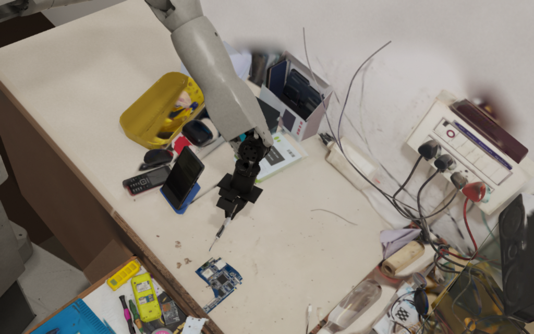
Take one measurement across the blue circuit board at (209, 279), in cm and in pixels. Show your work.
True size ≈ 10.0 cm
Edge pixels: (199, 267), (226, 297)
Size in the image = √((226 - 199)² + (297 - 267)²) = 40 px
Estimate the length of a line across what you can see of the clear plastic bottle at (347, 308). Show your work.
True size ≈ 5.4 cm
Edge pixels: (341, 301), (357, 318)
Size in the image = √((357 - 341)² + (318 - 301)²) = 23 px
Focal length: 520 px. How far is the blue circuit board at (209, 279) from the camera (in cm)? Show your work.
Distance = focal length · true size / size in the image = 520 · 10.0 / 40 = 130.0 cm
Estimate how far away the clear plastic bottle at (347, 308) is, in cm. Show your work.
Distance = focal length · true size / size in the image = 520 · 5.4 / 23 = 122.1 cm
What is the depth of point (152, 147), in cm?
144.7
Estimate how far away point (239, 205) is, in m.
1.27
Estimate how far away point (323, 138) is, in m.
1.55
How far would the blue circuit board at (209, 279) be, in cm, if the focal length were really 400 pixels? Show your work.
Distance = focal length · true size / size in the image = 400 · 10.0 / 40 = 100.0 cm
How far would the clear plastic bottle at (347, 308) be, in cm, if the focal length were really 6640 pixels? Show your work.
Distance = focal length · true size / size in the image = 6640 · 5.4 / 23 = 1559.0 cm
